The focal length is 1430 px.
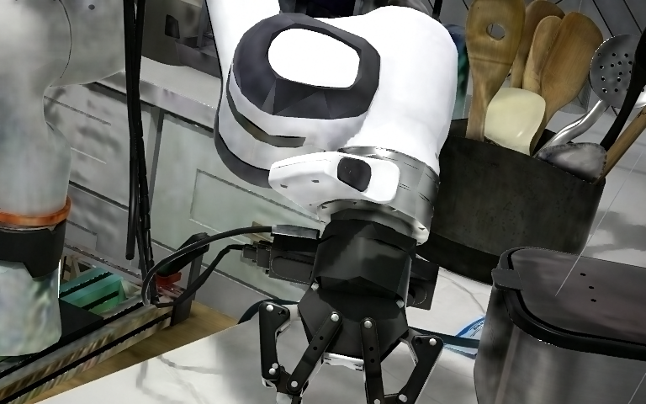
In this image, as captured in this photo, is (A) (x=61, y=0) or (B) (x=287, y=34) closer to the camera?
(B) (x=287, y=34)

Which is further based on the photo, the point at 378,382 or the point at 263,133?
the point at 263,133

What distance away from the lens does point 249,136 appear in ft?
3.69

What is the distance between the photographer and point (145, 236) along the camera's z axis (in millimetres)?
1304

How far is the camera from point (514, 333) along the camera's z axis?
836 mm

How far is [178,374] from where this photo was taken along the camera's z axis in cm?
123.7

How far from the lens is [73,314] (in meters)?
1.64

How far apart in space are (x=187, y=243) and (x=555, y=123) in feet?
2.32

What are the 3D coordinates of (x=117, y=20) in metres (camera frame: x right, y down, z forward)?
(-0.212, -0.187, 1.474)

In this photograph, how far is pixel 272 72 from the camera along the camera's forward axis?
106.4 cm

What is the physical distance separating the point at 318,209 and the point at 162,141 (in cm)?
102.5

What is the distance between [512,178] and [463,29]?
66.0cm

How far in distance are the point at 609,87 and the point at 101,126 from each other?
871 mm

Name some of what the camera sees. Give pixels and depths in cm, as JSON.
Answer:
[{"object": "wooden spatula", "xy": [498, 53], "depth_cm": 144.6}, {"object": "metal serving spoon", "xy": [590, 167], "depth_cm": 148.6}]

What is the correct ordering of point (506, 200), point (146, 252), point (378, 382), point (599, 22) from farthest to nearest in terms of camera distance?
point (599, 22)
point (506, 200)
point (146, 252)
point (378, 382)

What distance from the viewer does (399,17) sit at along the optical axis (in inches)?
43.93

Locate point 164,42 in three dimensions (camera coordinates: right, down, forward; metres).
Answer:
(-0.306, -0.308, 2.765)

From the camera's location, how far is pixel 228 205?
2038 millimetres
